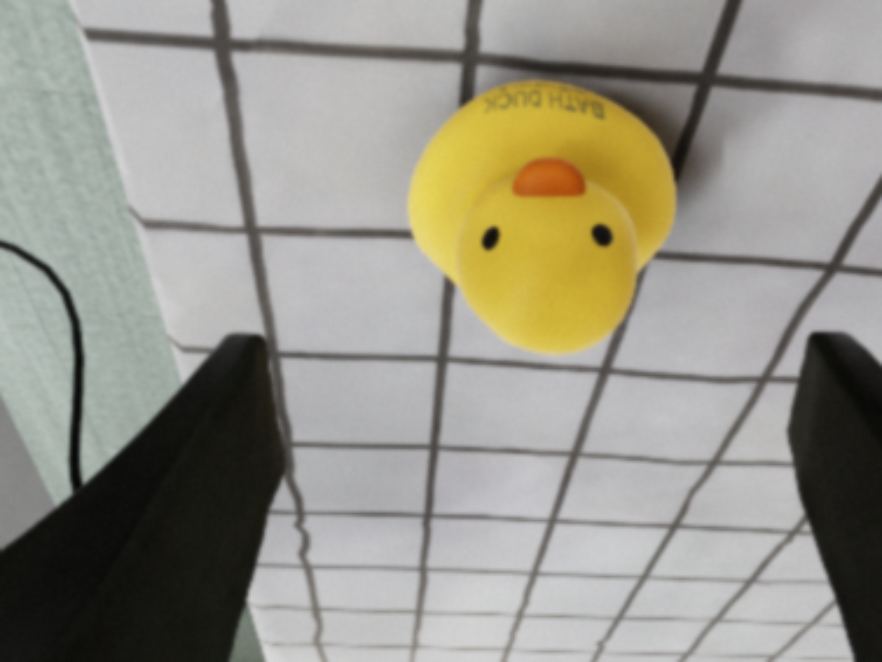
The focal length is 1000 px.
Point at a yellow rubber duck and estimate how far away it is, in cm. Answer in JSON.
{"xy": [579, 235], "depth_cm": 14.4}
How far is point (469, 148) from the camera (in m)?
0.160
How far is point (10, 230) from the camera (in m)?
1.450
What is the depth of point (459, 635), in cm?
41.3
